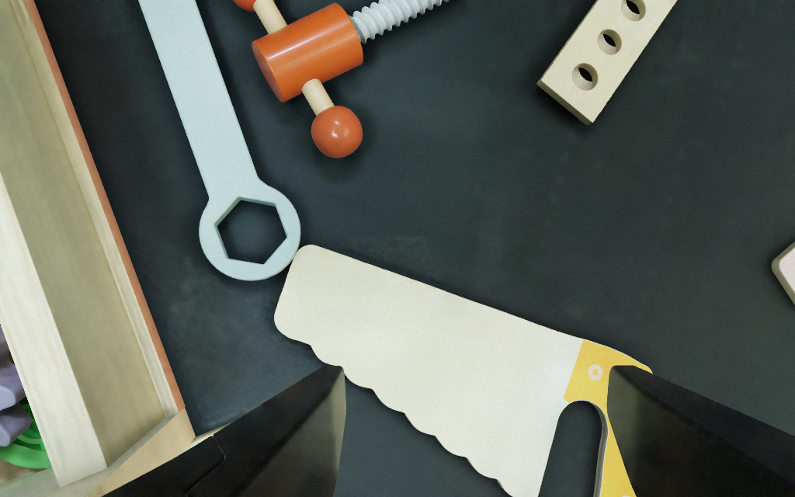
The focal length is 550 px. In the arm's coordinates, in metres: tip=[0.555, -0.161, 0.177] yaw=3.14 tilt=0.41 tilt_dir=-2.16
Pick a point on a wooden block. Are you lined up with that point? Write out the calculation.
Wooden block: pixel (557, 83)
Where the gripper would land: (382, 339)
Gap right in the picture ≈ 0.077 m
Gap up in the picture ≈ 0.107 m
Picture right, in the arm's axes = (cos(yaw), sin(yaw)) = (cos(3.14), sin(3.14)) = (-1.000, 0.002)
Picture up, in the arm's axes = (-sin(yaw), cos(yaw)) = (-0.002, -1.000)
Move = gap right × picture right + gap up × picture up = 0.077 × (-1.000, 0.002) + 0.107 × (-0.002, -1.000) = (-0.077, -0.107) m
Goal = tip + move = (0.555, -0.161) + (-0.077, -0.107) = (0.478, -0.268) m
Distance to move = √((-0.077)² + (-0.107)²) = 0.132 m
Lined up (within 0.02 m)? 0.132 ≥ 0.02, so no
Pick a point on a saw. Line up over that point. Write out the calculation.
Saw: pixel (513, 374)
Where the gripper would land: (382, 339)
Gap right in the picture ≈ 0.055 m
Gap up in the picture ≈ -0.016 m
Picture right, in the arm's axes = (cos(yaw), sin(yaw)) = (cos(3.14), sin(3.14)) = (-1.000, 0.002)
Picture up, in the arm's axes = (-sin(yaw), cos(yaw)) = (-0.002, -1.000)
Move = gap right × picture right + gap up × picture up = 0.055 × (-1.000, 0.002) + (-0.016) × (-0.002, -1.000) = (-0.055, 0.016) m
Goal = tip + move = (0.555, -0.161) + (-0.055, 0.016) = (0.500, -0.145) m
Distance to move = √((-0.055)² + 0.016²) = 0.057 m
Lined up already (within 0.02 m)? 0.057 ≥ 0.02, so no
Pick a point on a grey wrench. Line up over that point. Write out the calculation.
Grey wrench: pixel (199, 102)
Where the gripper would land: (382, 339)
Gap right in the picture ≈ -0.070 m
Gap up in the picture ≈ 0.092 m
Picture right, in the arm's axes = (cos(yaw), sin(yaw)) = (cos(3.14), sin(3.14)) = (-1.000, 0.002)
Picture up, in the arm's axes = (-sin(yaw), cos(yaw)) = (-0.002, -1.000)
Move = gap right × picture right + gap up × picture up = -0.070 × (-1.000, 0.002) + 0.092 × (-0.002, -1.000) = (0.070, -0.092) m
Goal = tip + move = (0.555, -0.161) + (0.070, -0.092) = (0.625, -0.253) m
Distance to move = √(0.070² + (-0.092)²) = 0.116 m
Lined up already (within 0.02 m)? 0.116 ≥ 0.02, so no
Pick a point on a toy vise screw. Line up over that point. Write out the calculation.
Toy vise screw: pixel (304, 71)
Where the gripper would land: (382, 339)
Gap right in the picture ≈ -0.030 m
Gap up in the picture ≈ 0.102 m
Picture right, in the arm's axes = (cos(yaw), sin(yaw)) = (cos(3.14), sin(3.14)) = (-1.000, 0.002)
Picture up, in the arm's axes = (-sin(yaw), cos(yaw)) = (-0.002, -1.000)
Move = gap right × picture right + gap up × picture up = -0.030 × (-1.000, 0.002) + 0.102 × (-0.002, -1.000) = (0.030, -0.102) m
Goal = tip + move = (0.555, -0.161) + (0.030, -0.102) = (0.585, -0.263) m
Distance to move = √(0.030² + (-0.102)²) = 0.106 m
Lined up already (within 0.02 m)? 0.106 ≥ 0.02, so no
